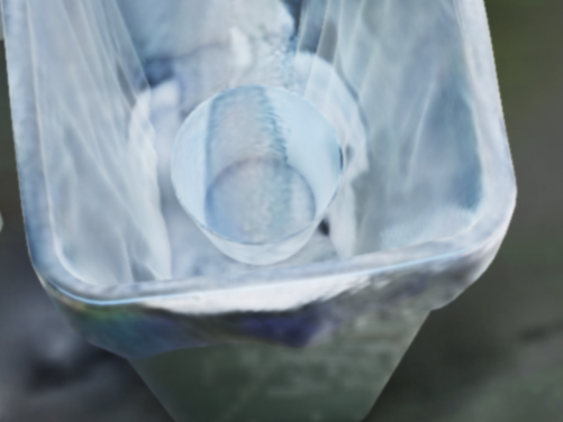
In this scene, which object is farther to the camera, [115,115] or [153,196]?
[153,196]

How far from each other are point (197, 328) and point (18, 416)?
0.72 m

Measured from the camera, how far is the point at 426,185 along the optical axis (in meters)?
1.12

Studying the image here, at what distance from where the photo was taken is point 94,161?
1.15m

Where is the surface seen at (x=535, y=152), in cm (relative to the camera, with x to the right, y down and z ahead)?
(27.7, -6.4, 177.0)

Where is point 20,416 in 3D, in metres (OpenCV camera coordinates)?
(-0.267, 0.211, 1.663)

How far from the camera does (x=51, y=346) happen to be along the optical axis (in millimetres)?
1691

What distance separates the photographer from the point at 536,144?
1.77 m

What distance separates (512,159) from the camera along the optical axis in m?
1.77

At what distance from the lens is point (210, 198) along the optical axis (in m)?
1.52

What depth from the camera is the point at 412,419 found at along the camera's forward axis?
1.66m

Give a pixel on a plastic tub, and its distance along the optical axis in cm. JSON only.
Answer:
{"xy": [238, 182], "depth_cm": 152.6}

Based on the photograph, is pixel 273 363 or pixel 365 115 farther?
pixel 365 115

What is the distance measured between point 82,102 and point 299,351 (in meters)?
0.24

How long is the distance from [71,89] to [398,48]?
0.799 ft

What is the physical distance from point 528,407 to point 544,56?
0.41m

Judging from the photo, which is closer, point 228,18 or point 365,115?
point 365,115

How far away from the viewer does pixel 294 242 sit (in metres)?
1.43
